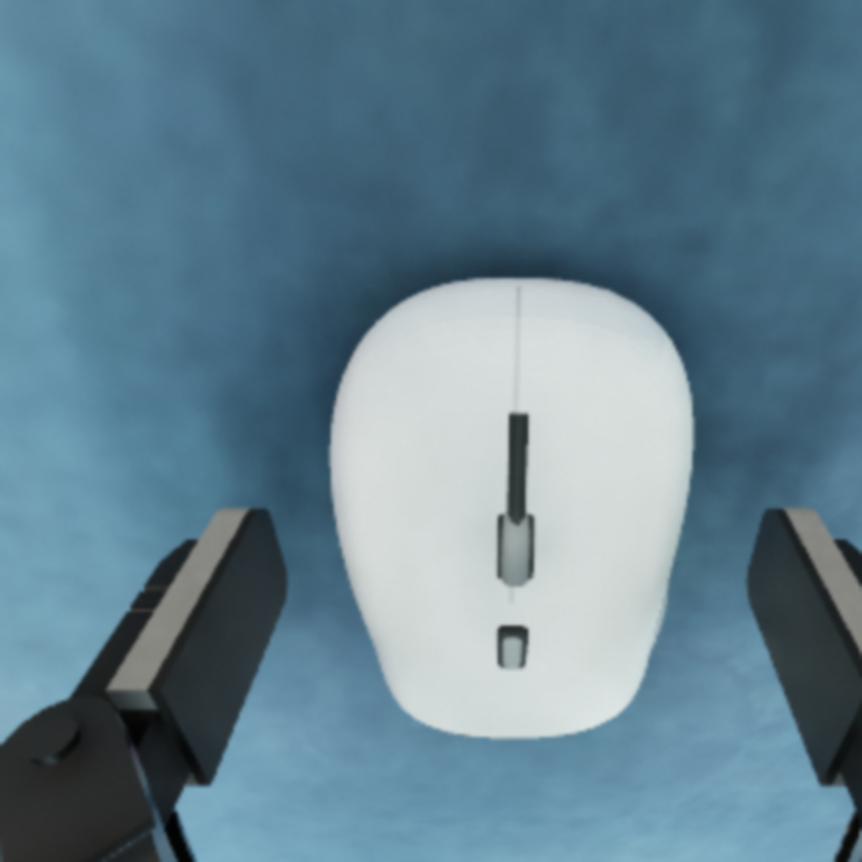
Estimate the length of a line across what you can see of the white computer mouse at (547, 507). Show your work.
Real span ~ 5.4 cm
Opposite edges: (333, 507), (683, 507)
Apparent span = 683 - 333 = 350 px
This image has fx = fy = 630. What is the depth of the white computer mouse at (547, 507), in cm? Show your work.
Depth = focal length * real span / apparent span = 630 * 5.4 / 350 = 9.7 cm
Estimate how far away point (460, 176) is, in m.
0.093
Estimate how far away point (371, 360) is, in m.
0.093
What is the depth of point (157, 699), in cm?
7.7
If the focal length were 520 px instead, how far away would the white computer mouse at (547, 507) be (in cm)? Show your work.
Depth = focal length * real span / apparent span = 520 * 5.4 / 350 = 8.0 cm
